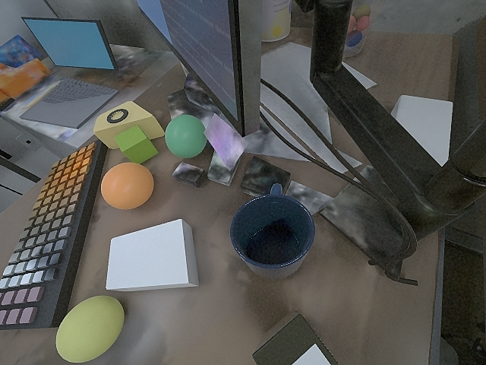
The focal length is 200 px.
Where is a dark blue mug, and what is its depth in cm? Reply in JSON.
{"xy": [266, 238], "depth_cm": 28.6}
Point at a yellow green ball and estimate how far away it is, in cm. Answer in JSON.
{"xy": [101, 329], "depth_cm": 22.3}
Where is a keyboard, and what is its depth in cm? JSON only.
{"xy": [29, 295], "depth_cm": 27.8}
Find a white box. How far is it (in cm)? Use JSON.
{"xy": [176, 267], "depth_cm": 25.4}
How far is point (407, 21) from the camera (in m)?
0.50
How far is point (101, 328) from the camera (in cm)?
22.3
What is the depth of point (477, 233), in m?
0.94
